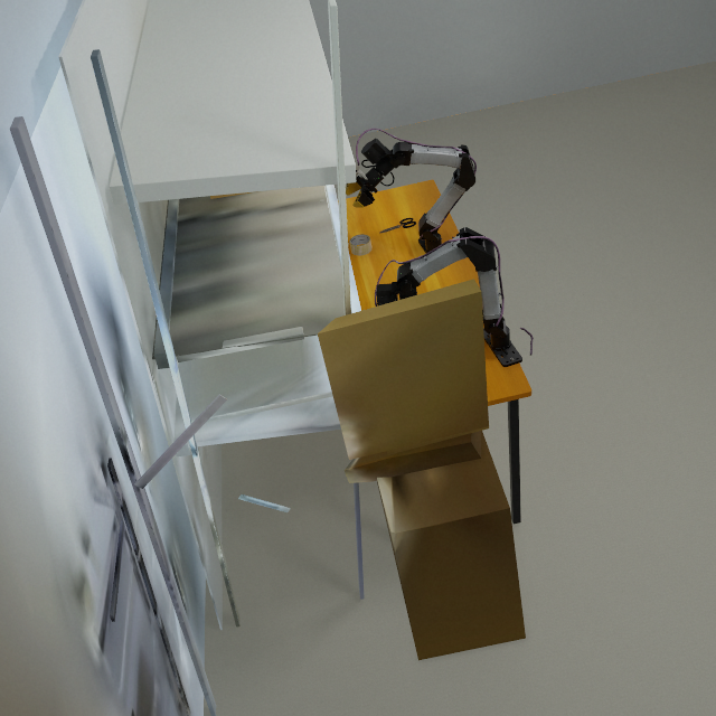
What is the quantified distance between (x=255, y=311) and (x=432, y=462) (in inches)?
26.27

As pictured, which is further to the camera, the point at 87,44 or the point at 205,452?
the point at 205,452

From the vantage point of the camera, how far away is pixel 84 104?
5.123 feet

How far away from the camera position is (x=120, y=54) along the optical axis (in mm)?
2024

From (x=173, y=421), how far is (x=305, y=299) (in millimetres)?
530

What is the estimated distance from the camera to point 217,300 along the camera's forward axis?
2.157 metres

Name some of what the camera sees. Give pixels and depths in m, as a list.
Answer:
- carton (461, 523): 2.119 m
- white shelving rack (187, 66): 2.164 m

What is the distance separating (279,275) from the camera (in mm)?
2217

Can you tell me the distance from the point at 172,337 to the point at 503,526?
3.443 feet

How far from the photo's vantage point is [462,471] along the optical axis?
2224mm

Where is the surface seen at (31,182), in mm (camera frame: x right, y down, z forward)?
(-533, -286, 1262)

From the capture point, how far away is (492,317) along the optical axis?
2451 mm

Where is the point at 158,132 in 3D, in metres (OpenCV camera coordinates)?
(-0.479, -0.540, 1.850)

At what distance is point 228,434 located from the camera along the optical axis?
2.203 m

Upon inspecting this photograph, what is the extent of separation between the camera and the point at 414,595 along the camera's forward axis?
233.0 cm

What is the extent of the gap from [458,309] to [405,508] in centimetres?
60.9

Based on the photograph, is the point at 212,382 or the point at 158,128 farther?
the point at 212,382

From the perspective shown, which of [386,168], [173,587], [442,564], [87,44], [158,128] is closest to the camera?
[87,44]
